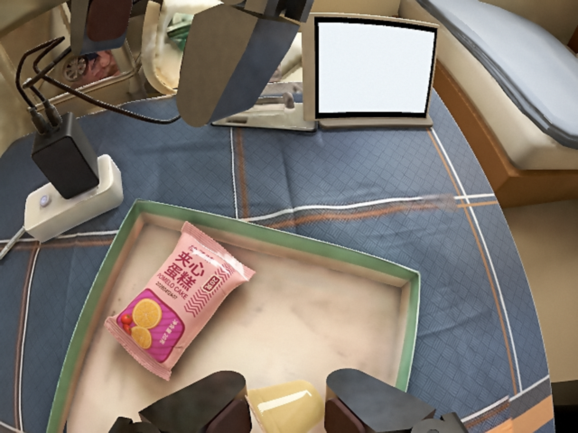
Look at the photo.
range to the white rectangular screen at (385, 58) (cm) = 25.5
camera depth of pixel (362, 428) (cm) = 9.1
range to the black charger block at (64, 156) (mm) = 185
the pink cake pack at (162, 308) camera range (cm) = 17.3
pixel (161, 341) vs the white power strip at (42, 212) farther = white power strip at (42, 212)
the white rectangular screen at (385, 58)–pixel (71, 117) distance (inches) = 11.8
